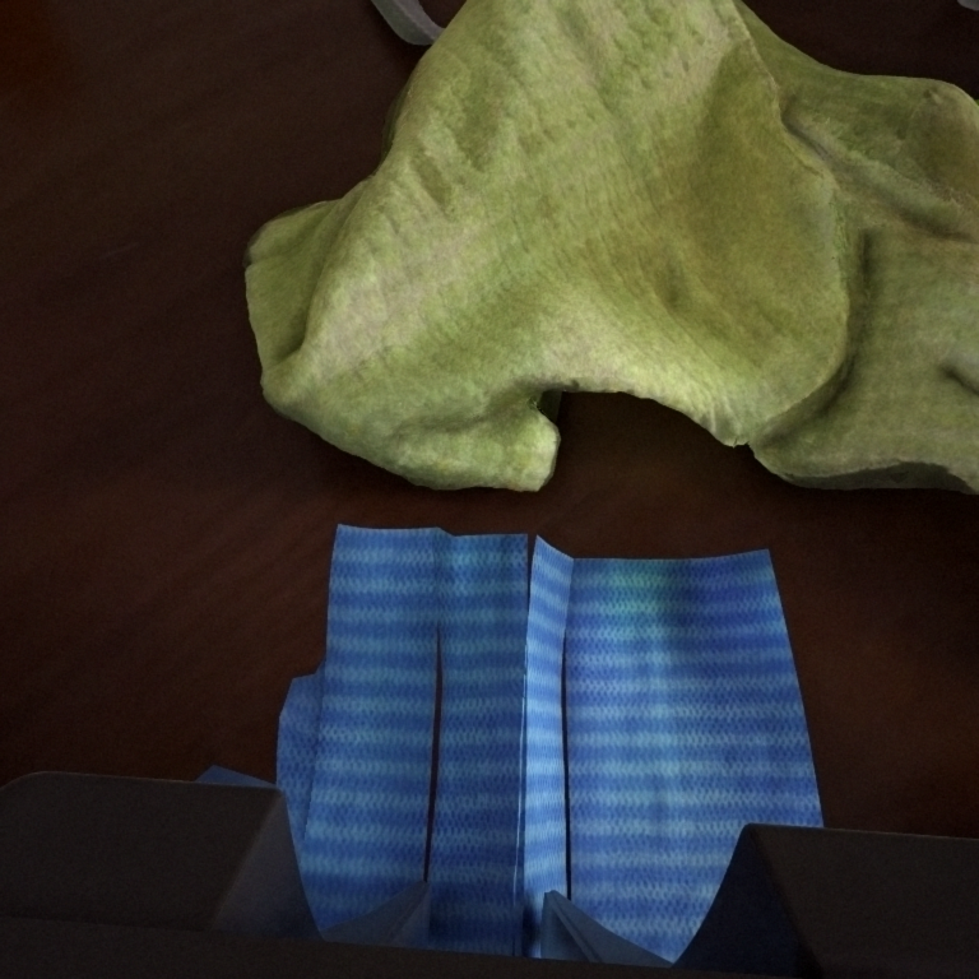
Prompt: If I want the fingers aimed exactly at point (x=644, y=708), how do I shift them without going forward?
A. right 4 cm; up 2 cm B. left 4 cm; up 2 cm
Response: A.

Prompt: How much more forward travel do the fingers need to be level with point (x=870, y=703)?
A. 5 cm B. 10 cm
Response: B.

Prompt: Quick one: gripper-relative move to point (x=718, y=773), all three components?
A. left 6 cm; up 1 cm; forward 3 cm B. right 6 cm; up 1 cm; forward 3 cm
Response: B.

Prompt: Determine if the end effector, advanced 2 cm along its pointing direction, would still be short of point (x=644, y=708).
A. Yes B. No
Response: A.

